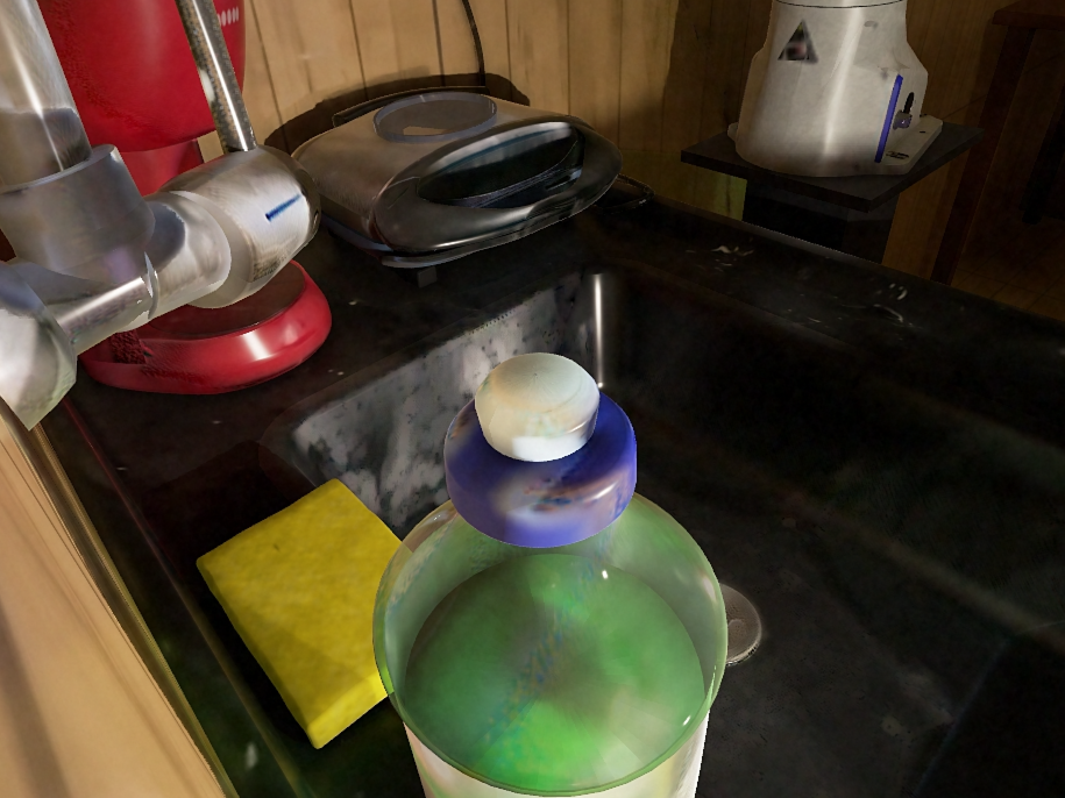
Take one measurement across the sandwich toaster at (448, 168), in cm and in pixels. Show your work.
True size: about 22.0 cm
Opposite edges: (323, 226), (566, 114)
Size in the image = sqrt((566 - 323)^2 + (226 - 114)^2) = 268 px
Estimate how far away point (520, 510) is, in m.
0.094
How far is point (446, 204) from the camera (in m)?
0.537
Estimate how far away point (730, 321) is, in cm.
51.3
